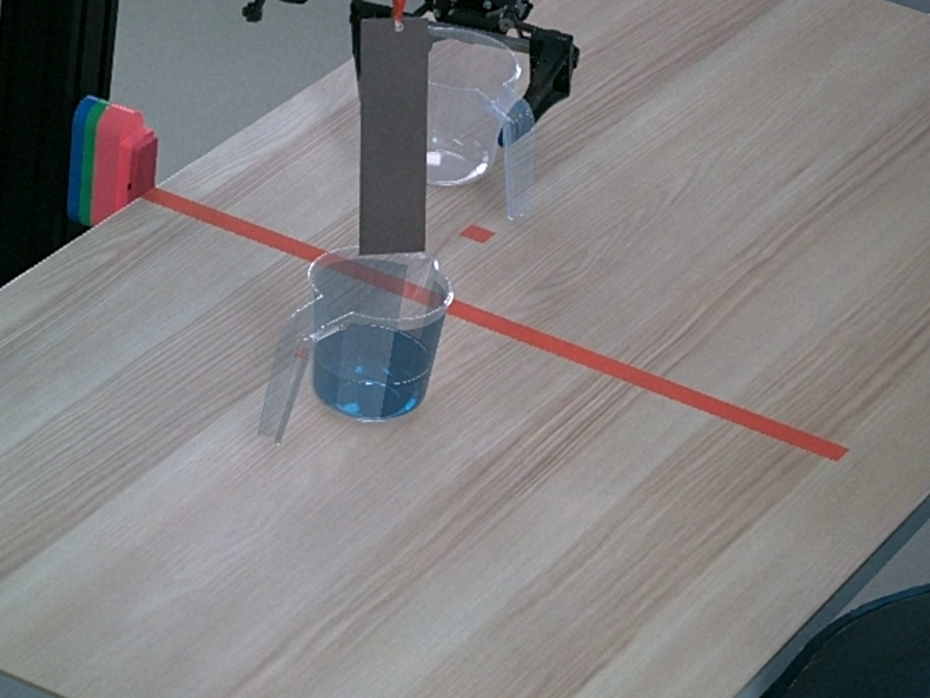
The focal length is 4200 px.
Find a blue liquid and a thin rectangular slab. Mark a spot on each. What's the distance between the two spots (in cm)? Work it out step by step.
Blue liquid: at (375, 371), depth ≈ 264.2 cm
Thin rectangular slab: at (400, 183), depth ≈ 263.3 cm
Gap across the image ≈ 11.9 cm
Depth gap = 264.2 − 263.3 = 0.9 cm
Straight-line distance = √(gap across the image² + depth gap²) = √(11.9² + 0.9²) = 11.9 cm
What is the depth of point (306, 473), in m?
2.619
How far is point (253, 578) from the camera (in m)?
2.510
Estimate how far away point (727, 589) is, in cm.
255.5
